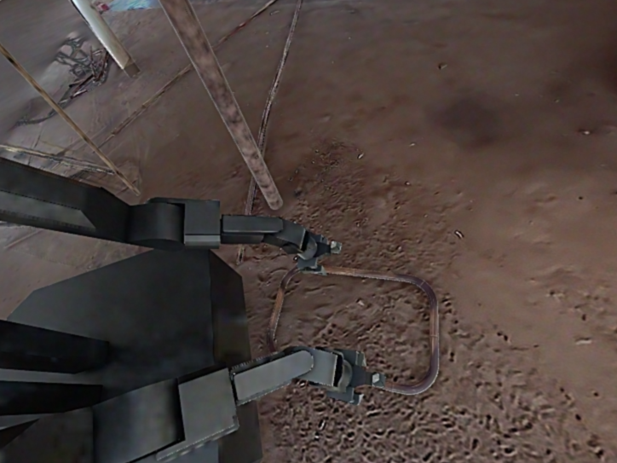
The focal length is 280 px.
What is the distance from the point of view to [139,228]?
59.6 centimetres

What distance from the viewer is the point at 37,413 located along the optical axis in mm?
491

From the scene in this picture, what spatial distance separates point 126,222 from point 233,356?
15.49 inches

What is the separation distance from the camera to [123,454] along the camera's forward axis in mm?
381

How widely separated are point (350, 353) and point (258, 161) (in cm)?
62.5

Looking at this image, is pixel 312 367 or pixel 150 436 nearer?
pixel 150 436

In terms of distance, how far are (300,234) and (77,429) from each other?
522 millimetres

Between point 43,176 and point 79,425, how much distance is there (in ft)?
1.24

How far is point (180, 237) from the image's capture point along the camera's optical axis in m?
0.63

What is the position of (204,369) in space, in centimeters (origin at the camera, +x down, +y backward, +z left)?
(23.4, -47.0, 17.6)

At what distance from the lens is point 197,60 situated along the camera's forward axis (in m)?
0.63

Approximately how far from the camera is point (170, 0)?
1.762ft

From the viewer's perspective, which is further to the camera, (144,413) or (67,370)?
(67,370)

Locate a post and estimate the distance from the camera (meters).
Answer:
(248,147), 0.838 meters

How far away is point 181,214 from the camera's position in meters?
0.65

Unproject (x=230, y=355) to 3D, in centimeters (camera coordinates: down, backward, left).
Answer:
(30.0, -66.7, 18.6)

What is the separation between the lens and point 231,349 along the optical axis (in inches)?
26.88

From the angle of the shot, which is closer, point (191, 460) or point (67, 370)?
point (191, 460)
